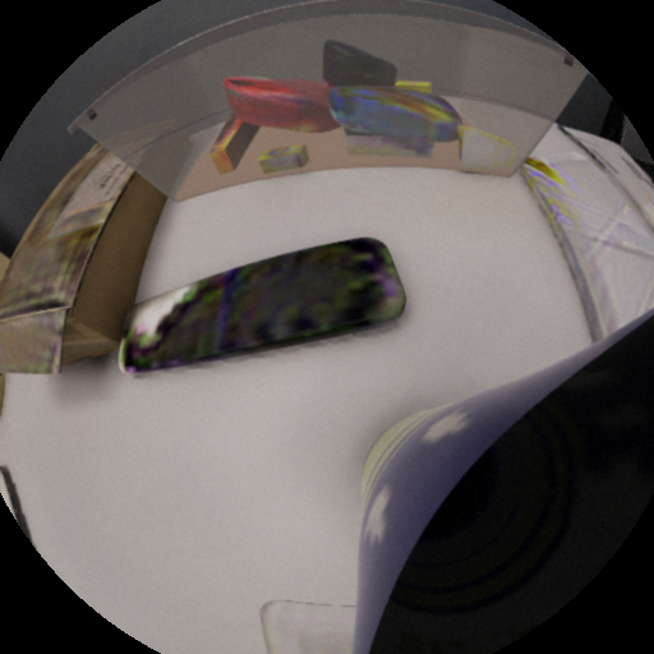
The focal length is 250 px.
Q: Say the depth of the black phone at pixel column 173, row 318.
[a] 4.5 inches
[b] 2.1 inches
A: a
Q: So how far away from us is the translucent bin at pixel column 322, row 74 in this picture?
[a] 5.5 inches
[b] 1.8 inches
[c] 3.2 inches
[d] 9.6 inches
A: c
Q: Is the spot at column 309, row 332 or the spot at column 335, row 234 the nearer one?
[a] the spot at column 335, row 234
[b] the spot at column 309, row 332
A: b
Q: Is the spot at column 229, row 308 less than 2 inches away from where the picture was taken?
[a] Yes
[b] No
A: b
Q: how far the black phone at pixel column 173, row 318 from the translucent bin at pixel column 322, row 74
[a] 9.4 inches
[b] 3.5 inches
[c] 5.8 inches
A: c
Q: If you measured straight from the spot at column 592, row 272 to the spot at column 282, row 211 with a ruler, what would you get?
[a] 1.7 inches
[b] 7.7 inches
[c] 3.7 inches
A: b
Q: Give the 3D distance separating the spot at column 530, row 342 and the spot at column 335, row 234.
[a] 1.0 inches
[b] 4.5 inches
[c] 2.1 inches
[d] 0.5 inches
A: b
Q: How far apart, point to point, are the spot at column 229, row 308 and the spot at column 141, row 364?
[a] 1.5 inches
[b] 1.0 inches
[c] 2.4 inches
A: c
